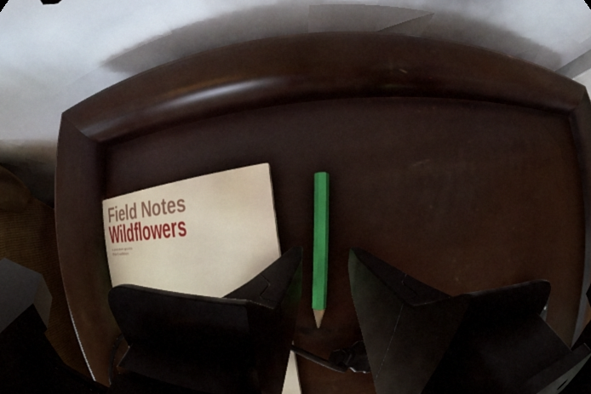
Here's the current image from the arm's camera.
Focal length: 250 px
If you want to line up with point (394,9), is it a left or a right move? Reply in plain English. The side of the gripper that point (394,9) is on is the right.
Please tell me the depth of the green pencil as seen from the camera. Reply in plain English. Seen from the camera, the green pencil lies at a depth of 129mm.
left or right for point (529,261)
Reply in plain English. For alignment with point (529,261), the direction of travel is right.
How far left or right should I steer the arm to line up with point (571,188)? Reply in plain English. Centering the tool tip on point (571,188) calls for a sideways translation of 255mm right.
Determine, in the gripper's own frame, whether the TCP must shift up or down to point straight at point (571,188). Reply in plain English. In the gripper's own frame, the vertical direction toward point (571,188) is up.
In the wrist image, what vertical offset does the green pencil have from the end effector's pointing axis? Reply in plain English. To line the gripper up with the green pencil in its own frame, it must move 12mm down.
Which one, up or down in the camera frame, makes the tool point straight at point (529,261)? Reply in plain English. In this camera frame, the fingers aim at point (529,261) once they move down.
